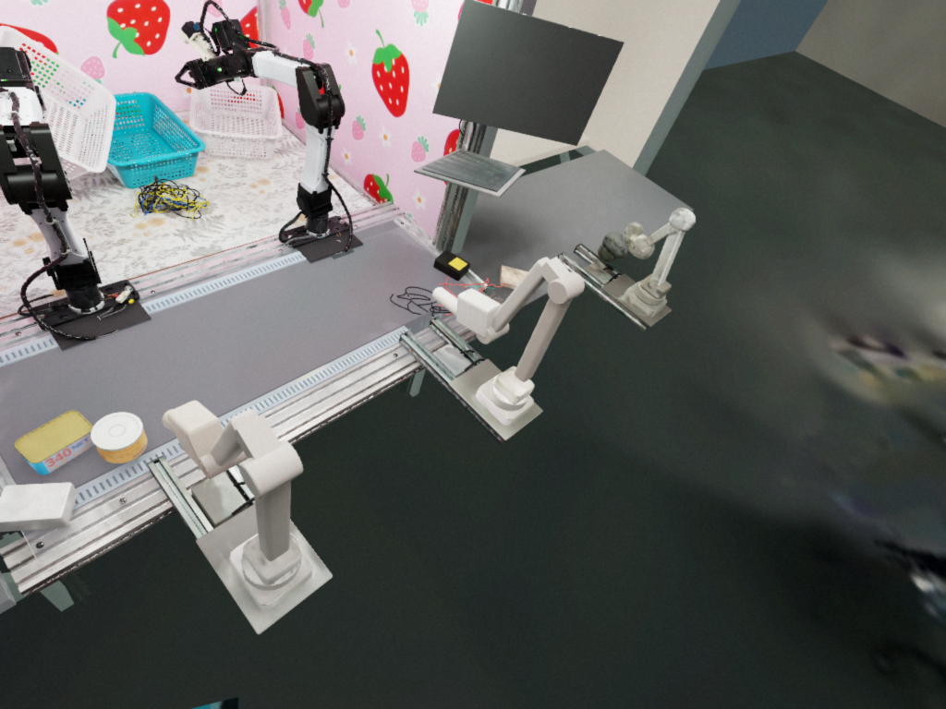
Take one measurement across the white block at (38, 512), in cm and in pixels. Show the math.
Actual span ≈ 7.5 cm
Opposite edges: (37, 483), (39, 528)
Span in the image = √((39 − 37)² + (528 − 483)²) = 45 px
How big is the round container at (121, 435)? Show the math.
Actual span ≈ 9.6 cm
Opposite edges: (108, 414), (131, 460)
Span in the image = √((131 − 108)² + (460 − 414)²) = 51 px
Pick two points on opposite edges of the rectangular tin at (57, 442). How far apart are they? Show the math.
Actual span ≈ 8.0 cm
Opposite edges: (46, 423), (69, 461)
Span in the image = √((69 − 46)² + (461 − 423)²) = 44 px
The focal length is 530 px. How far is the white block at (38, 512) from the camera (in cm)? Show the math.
Distance from the camera = focal length × actual span ÷ span in the image = 530 × 7.5 ÷ 45 = 88.3 cm
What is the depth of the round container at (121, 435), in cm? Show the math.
Distance from the camera = focal length × actual span ÷ span in the image = 530 × 9.6 ÷ 51 = 99.8 cm
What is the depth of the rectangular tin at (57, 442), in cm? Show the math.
Distance from the camera = focal length × actual span ÷ span in the image = 530 × 8.0 ÷ 44 = 96.4 cm
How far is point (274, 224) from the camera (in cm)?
156.5
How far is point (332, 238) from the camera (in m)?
1.574
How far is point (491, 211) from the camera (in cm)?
190.9
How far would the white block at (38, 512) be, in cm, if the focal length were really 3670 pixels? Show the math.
Distance from the camera = focal length × actual span ÷ span in the image = 3670 × 7.5 ÷ 45 = 611.7 cm
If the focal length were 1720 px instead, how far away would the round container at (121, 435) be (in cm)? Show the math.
Distance from the camera = focal length × actual span ÷ span in the image = 1720 × 9.6 ÷ 51 = 323.8 cm
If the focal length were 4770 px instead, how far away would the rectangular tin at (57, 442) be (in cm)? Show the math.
Distance from the camera = focal length × actual span ÷ span in the image = 4770 × 8.0 ÷ 44 = 867.3 cm
